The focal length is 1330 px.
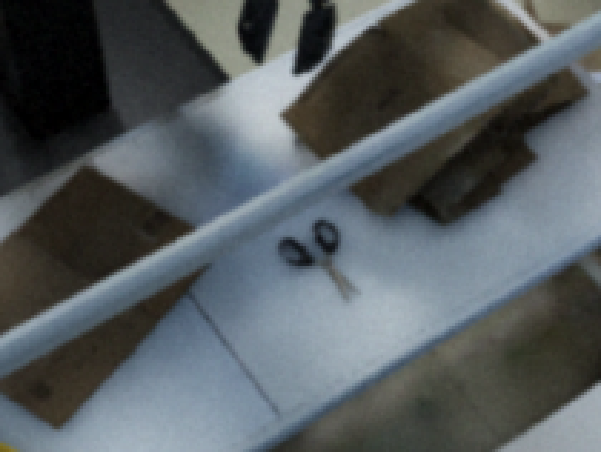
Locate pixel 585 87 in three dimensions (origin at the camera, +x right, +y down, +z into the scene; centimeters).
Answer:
(41.4, -20.1, 193.2)

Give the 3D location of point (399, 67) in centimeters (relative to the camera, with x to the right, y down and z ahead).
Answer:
(13.6, -21.9, 183.5)

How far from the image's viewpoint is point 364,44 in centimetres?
185.0

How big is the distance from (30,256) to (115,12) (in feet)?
2.54

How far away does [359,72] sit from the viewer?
6.058ft

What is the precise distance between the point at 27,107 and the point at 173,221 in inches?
19.45

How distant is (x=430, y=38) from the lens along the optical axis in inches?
73.10

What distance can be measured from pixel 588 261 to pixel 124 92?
0.85m

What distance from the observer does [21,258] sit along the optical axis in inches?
68.92

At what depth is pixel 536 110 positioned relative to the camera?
1.87 meters

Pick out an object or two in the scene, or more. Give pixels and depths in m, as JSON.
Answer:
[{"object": "flattened cardboard box", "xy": [505, 35], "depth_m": 1.872}]

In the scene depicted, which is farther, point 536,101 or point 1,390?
point 536,101

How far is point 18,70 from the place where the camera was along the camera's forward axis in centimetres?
208.5

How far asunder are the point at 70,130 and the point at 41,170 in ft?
0.31

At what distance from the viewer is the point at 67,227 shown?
1781mm

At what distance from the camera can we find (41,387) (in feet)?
5.38
